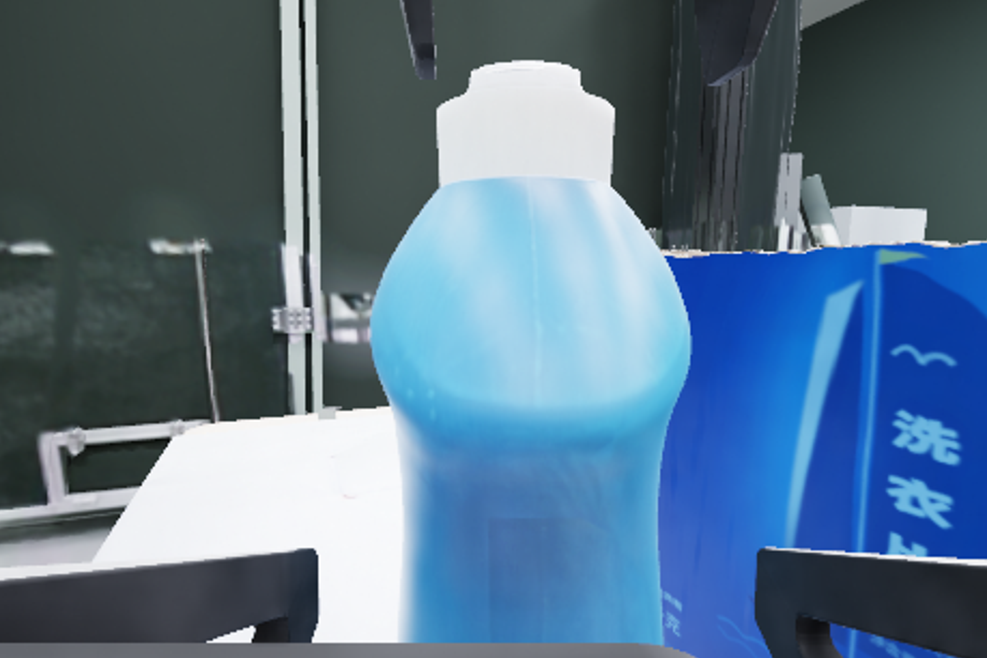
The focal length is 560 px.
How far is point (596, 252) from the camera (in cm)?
7.5
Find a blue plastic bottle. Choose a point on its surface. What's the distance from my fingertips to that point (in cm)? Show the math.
Where the fingertips would meet: pixel (537, 583), depth ≈ 10.6 cm
Blue plastic bottle: pixel (508, 405), depth ≈ 6.3 cm
Forward = object depth - fingertip depth = 6.3 - 10.6 = -4.3 cm
Right of the fingertips ≈ -0.5 cm
Down from the fingertips ≈ -3.6 cm
Total distance = √(forward² + right² + down²) = √((-4.3)² + (-0.5)² + (-3.6)²) = 5.6 cm
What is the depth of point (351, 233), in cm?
186.7
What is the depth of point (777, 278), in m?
0.154
